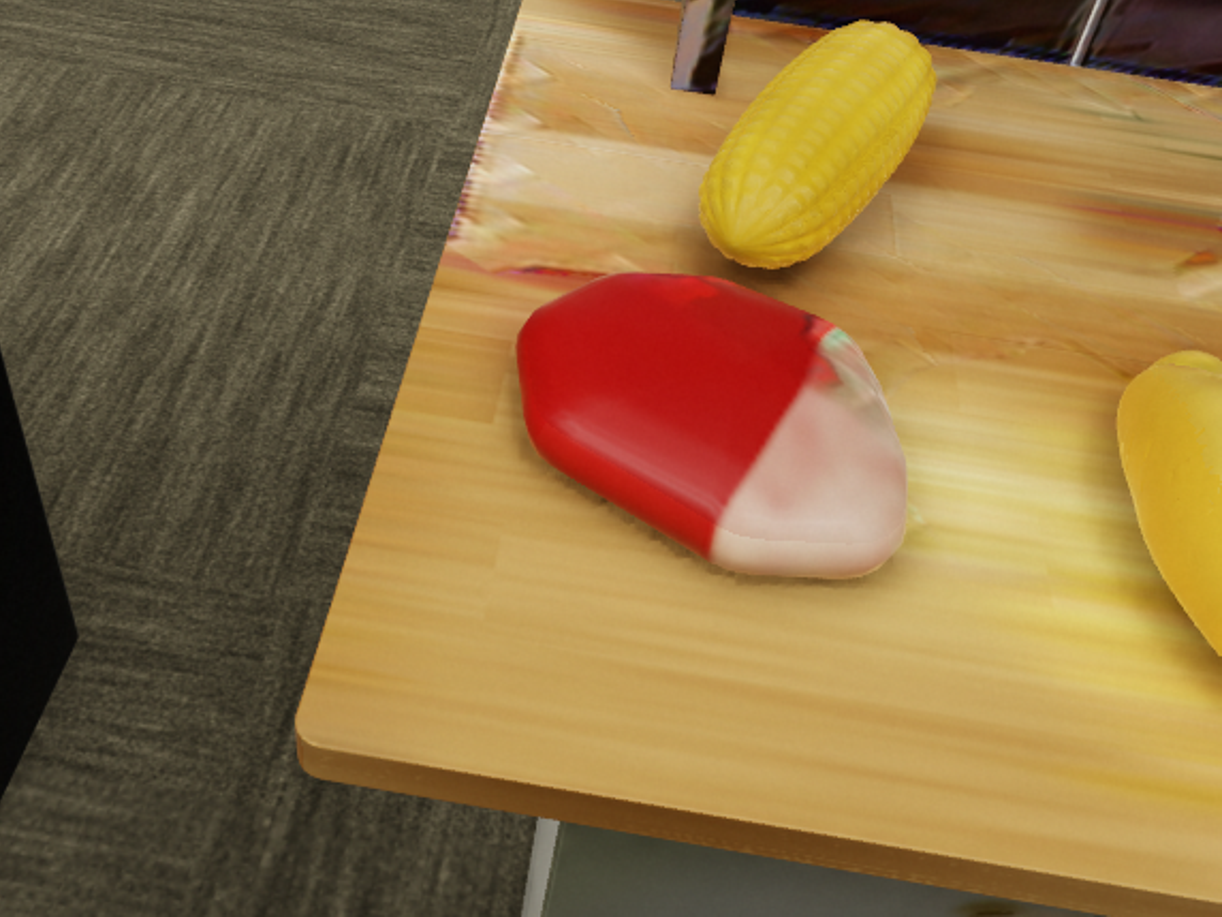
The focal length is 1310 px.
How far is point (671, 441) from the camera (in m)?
0.228
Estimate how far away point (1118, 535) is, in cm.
24.4
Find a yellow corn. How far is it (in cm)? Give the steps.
Pixel: (844, 125)
Endpoints: (760, 94), (875, 194)
Apparent span = √((875 - 760)² + (194 - 94)²) = 152 px
Actual span ≈ 3.5 cm
Distance from the camera = focal length × actual span / apparent span = 1310 × 3.5 / 152 = 30.2 cm
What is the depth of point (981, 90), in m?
0.356
